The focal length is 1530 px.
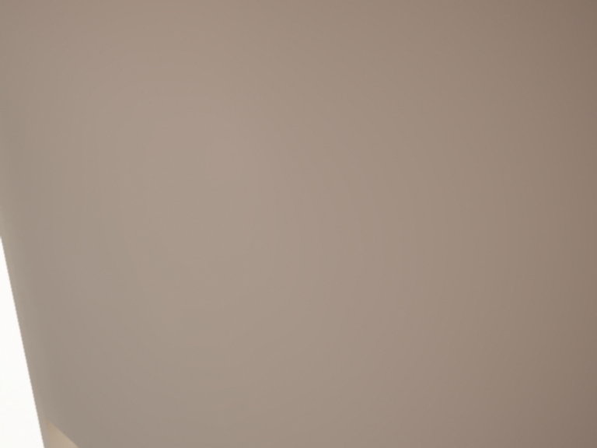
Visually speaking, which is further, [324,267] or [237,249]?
[237,249]

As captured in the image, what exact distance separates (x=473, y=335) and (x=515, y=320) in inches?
2.52

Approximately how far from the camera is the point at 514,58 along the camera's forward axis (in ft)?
3.643

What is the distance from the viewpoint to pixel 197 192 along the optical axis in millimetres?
1565

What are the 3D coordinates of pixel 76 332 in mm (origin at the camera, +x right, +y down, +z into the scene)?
(-288, 141, 1987)

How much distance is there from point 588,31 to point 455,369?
415mm

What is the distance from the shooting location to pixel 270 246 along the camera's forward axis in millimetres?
1504

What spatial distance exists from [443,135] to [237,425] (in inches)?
25.38

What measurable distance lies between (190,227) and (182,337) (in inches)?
7.53

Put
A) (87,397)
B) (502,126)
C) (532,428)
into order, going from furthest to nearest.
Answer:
(87,397), (532,428), (502,126)

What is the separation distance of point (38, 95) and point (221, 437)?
45.2cm

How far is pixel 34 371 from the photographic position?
2175 millimetres

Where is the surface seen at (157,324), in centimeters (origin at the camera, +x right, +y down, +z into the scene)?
(-16.5, 11.8, 178.9)

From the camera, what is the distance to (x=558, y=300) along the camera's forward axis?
1204 mm

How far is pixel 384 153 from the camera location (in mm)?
1287

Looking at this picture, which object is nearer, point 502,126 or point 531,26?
point 531,26

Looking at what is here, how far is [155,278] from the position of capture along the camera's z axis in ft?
5.688

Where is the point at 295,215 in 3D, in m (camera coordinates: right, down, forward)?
(-0.003, -0.008, 1.441)

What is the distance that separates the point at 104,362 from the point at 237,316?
0.392 m

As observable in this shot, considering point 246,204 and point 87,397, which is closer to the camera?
point 246,204

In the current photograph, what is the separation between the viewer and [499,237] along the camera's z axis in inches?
48.13

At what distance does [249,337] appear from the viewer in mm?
1630

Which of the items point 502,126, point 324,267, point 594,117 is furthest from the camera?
point 324,267
